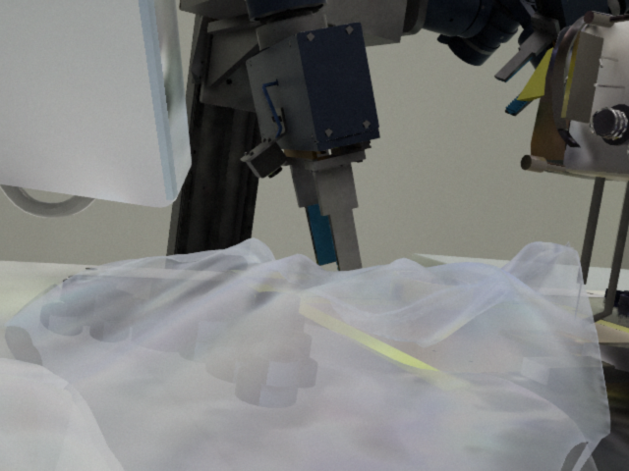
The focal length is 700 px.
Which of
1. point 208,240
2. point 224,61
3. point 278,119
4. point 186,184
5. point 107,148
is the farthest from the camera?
point 208,240

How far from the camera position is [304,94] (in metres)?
0.440

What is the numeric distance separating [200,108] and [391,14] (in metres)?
0.348

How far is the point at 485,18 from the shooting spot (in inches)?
46.66

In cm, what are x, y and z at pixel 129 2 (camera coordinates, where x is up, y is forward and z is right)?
(7.0, 20.9, -5.6)

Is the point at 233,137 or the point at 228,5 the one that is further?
the point at 233,137

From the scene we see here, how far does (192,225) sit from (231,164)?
0.425 ft

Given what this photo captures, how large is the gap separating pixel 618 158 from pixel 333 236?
220 mm

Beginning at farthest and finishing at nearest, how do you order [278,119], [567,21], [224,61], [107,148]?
[224,61] > [567,21] > [278,119] > [107,148]

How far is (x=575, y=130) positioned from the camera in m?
0.560

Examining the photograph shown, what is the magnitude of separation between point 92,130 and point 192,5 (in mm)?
800

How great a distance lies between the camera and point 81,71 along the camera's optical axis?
9.11 inches

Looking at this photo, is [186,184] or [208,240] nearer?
[186,184]

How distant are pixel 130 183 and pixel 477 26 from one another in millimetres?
1040

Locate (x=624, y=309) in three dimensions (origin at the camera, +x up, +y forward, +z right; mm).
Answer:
(-94, 899, 395)

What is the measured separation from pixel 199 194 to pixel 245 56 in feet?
0.964

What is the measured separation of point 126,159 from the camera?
0.850 ft

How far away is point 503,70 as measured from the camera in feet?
2.844

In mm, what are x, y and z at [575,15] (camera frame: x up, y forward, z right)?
(269, 859, 318)

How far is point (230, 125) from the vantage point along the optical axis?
1201 mm

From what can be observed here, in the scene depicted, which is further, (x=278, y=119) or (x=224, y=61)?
(x=224, y=61)

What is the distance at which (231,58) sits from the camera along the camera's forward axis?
105.9cm

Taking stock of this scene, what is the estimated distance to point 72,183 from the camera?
27.3 centimetres
